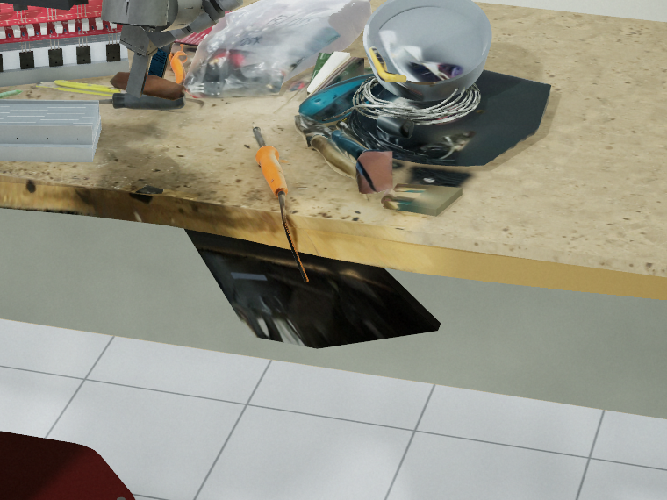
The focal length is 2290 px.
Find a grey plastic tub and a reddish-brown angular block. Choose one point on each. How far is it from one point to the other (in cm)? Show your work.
Grey plastic tub: at (433, 28), depth ≈ 328.5 cm
Reddish-brown angular block: at (377, 169), depth ≈ 308.3 cm
Offset across the image ≈ 22.2 cm
Depth offset = 328.5 − 308.3 = 20.2 cm
Distance = √(offset across the image² + depth offset²) = √(22.2² + 20.2²) = 30.0 cm
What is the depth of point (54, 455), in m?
3.254
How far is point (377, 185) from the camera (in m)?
3.061
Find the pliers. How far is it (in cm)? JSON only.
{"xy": [348, 148], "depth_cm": 315.5}
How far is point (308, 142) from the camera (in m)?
3.188
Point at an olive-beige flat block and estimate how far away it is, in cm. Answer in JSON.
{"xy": [439, 199], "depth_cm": 303.7}
